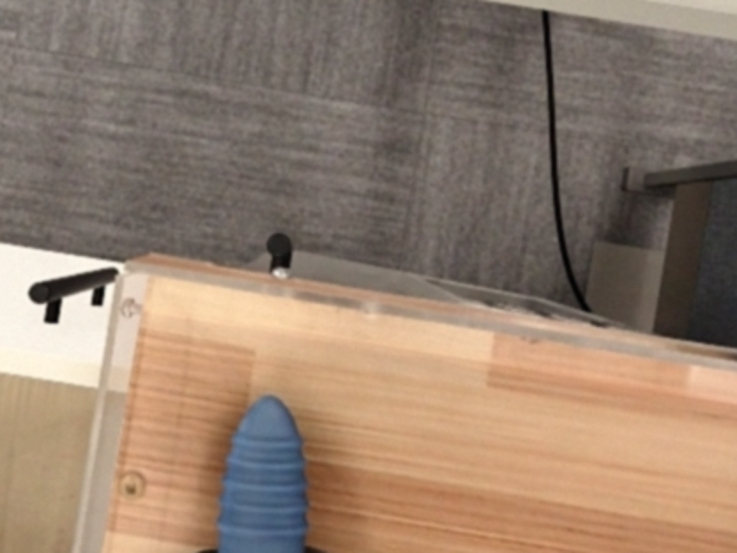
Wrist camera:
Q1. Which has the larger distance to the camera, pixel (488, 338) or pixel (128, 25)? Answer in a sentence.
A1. The farther one is pixel (128, 25).

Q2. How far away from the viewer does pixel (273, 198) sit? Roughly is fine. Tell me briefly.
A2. Looks like 31 inches.

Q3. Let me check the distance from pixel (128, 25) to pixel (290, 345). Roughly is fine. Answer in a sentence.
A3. It comes to 27 inches.

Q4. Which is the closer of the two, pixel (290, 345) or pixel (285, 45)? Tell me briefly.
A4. Pixel (290, 345), I think.

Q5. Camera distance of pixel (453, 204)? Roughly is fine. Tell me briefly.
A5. Close to 31 inches.

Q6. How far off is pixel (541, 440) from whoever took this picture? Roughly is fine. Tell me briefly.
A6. About 8 inches from the camera.

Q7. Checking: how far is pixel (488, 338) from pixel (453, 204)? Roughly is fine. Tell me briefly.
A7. Roughly 24 inches in a straight line.

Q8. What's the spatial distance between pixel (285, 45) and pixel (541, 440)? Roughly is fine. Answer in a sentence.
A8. My estimate is 26 inches.

